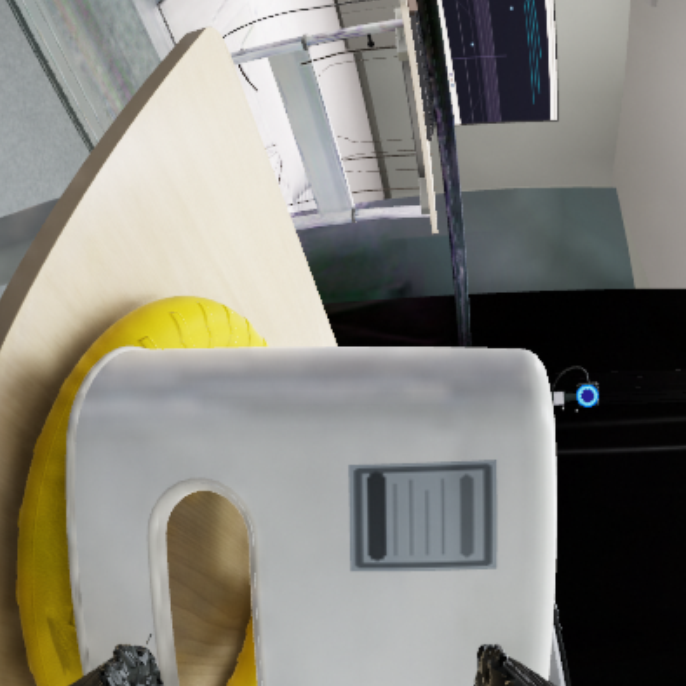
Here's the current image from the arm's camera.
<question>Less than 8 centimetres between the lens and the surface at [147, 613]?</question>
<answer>no</answer>
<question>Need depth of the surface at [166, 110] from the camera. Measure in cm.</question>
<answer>The camera is 29.7 centimetres from the surface at [166, 110].</answer>
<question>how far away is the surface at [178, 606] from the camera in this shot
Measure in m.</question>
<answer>Roughly 0.268 metres from the viewpoint.</answer>
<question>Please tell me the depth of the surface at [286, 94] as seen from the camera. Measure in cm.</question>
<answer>The depth is 169.1 centimetres.</answer>
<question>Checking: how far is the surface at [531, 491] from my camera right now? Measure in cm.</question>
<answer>Estimated at 12.6 centimetres.</answer>
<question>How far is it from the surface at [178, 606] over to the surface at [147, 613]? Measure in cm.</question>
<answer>roughly 15.2 centimetres</answer>
